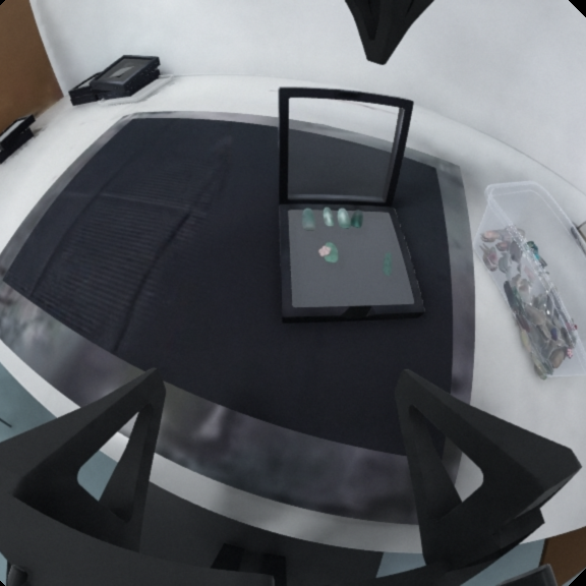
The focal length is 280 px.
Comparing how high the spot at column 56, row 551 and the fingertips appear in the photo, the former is lower.
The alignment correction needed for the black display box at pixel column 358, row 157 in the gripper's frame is 5.5 centimetres to the right and 8.6 centimetres up.
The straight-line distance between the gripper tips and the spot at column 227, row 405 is 5.4 centimetres.
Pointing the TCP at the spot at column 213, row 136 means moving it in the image up.
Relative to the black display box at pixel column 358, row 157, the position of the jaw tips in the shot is lower.
